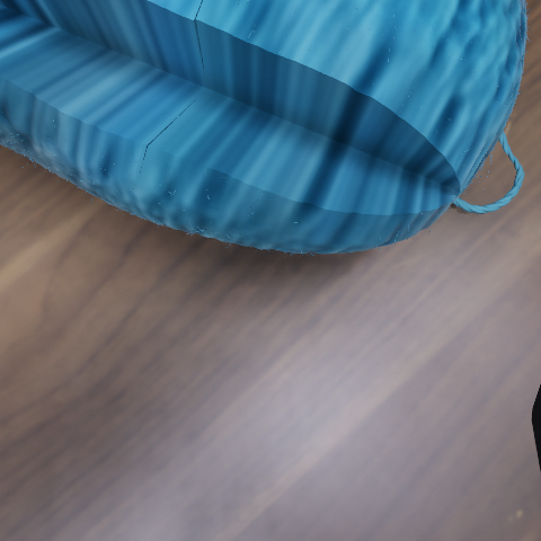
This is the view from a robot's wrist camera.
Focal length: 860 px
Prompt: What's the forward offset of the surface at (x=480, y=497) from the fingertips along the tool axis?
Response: Measured along the approach axis, the fingertips are short of the surface at (x=480, y=497) by 8.5 cm.

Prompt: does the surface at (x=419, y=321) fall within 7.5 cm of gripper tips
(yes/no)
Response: No

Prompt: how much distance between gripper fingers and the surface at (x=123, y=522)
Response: Distance from the claw tips to the surface at (x=123, y=522) is estimated at 15.9 cm.

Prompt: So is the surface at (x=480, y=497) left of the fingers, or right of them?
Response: The surface at (x=480, y=497) lies to the gripper's right.

